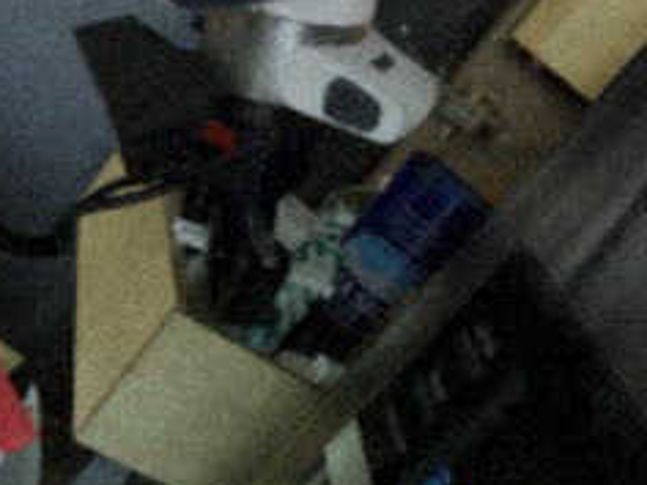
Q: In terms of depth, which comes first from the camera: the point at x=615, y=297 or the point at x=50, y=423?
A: The point at x=615, y=297.
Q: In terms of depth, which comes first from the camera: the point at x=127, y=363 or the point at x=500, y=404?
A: The point at x=500, y=404.
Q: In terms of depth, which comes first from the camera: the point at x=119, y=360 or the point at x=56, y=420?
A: The point at x=119, y=360.
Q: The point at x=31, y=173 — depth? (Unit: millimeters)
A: About 864 millimetres.
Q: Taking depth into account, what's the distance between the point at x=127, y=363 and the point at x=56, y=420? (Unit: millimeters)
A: About 423 millimetres.
